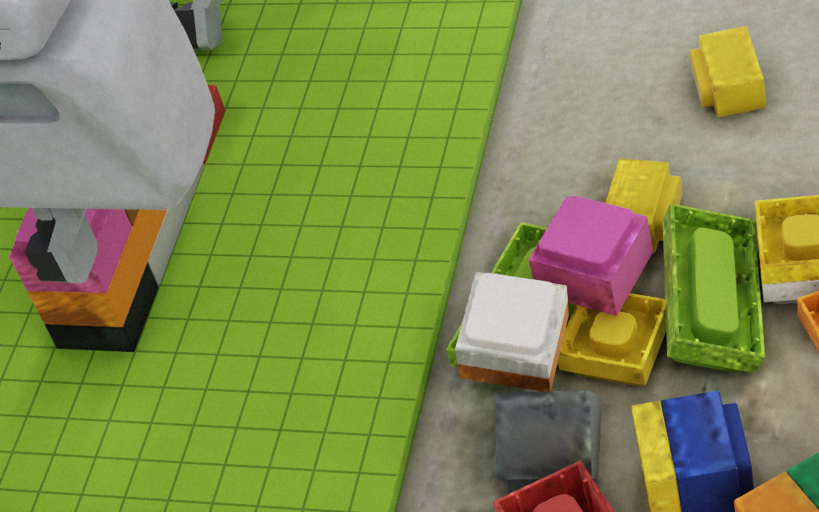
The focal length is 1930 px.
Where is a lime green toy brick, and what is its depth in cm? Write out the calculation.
Pixel: (721, 246)
Edges: (664, 289), (759, 286)
Apparent span = √((759 - 664)² + (289 - 286)²) = 95 px
Real span ≈ 3.3 cm
Depth = focal length × real span / apparent span = 1930 × 3.3 / 95 = 67.0 cm
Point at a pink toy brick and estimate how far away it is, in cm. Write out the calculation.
Pixel: (602, 265)
Edges: (548, 226), (638, 277)
Apparent span = √((638 - 548)² + (277 - 226)²) = 103 px
Real span ≈ 3.7 cm
Depth = focal length × real span / apparent span = 1930 × 3.7 / 103 = 69.3 cm
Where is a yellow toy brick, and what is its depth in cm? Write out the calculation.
Pixel: (743, 85)
Edges: (694, 79), (759, 65)
Apparent span = √((759 - 694)² + (79 - 65)²) = 66 px
Real span ≈ 2.6 cm
Depth = focal length × real span / apparent span = 1930 × 2.6 / 66 = 76.0 cm
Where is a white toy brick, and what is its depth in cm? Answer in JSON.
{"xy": [505, 322], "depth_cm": 64.2}
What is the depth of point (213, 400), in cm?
69.0
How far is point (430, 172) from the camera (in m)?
0.746
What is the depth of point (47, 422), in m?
0.698
